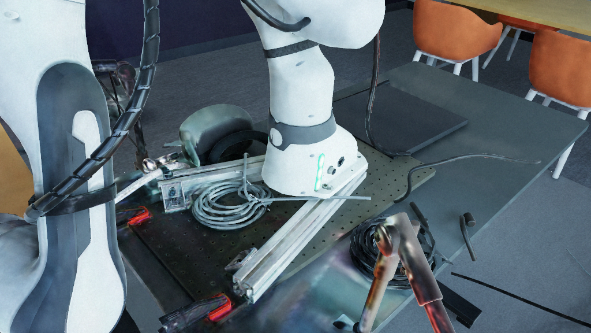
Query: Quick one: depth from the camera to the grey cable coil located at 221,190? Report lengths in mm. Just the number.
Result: 855
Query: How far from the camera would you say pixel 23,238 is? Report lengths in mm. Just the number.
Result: 383
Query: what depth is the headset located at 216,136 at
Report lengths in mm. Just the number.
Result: 918
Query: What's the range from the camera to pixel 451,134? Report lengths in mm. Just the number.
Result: 1118
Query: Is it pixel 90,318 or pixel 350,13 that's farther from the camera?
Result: pixel 350,13
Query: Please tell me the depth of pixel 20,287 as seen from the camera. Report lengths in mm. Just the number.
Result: 346
